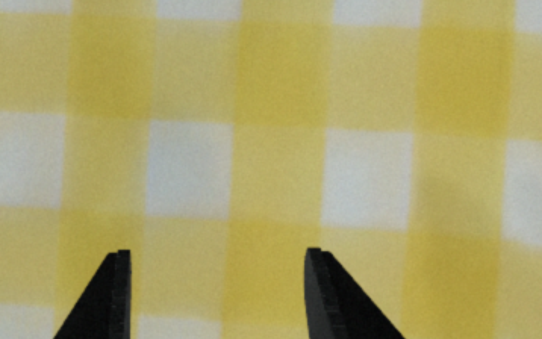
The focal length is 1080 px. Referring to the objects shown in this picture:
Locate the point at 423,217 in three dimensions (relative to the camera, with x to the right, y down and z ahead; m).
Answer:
(0.045, 0.014, 0.325)

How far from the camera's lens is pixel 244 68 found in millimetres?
327

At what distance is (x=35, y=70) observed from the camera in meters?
0.33

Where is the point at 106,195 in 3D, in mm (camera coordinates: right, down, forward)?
(-51, 8, 331)

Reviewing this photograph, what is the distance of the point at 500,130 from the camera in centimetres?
32.3

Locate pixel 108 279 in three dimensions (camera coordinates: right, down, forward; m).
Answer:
(-0.020, 0.014, 0.134)

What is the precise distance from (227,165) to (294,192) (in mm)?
22

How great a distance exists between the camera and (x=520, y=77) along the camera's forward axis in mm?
322

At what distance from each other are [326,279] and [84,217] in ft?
0.68

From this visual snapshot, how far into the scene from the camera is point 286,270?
328mm

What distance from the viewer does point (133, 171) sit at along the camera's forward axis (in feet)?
1.08

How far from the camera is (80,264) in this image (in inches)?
13.07

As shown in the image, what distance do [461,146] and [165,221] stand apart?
9.1 centimetres

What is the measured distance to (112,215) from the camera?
0.33 meters

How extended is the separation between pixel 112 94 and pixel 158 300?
6.5cm

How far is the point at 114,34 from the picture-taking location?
0.33 m
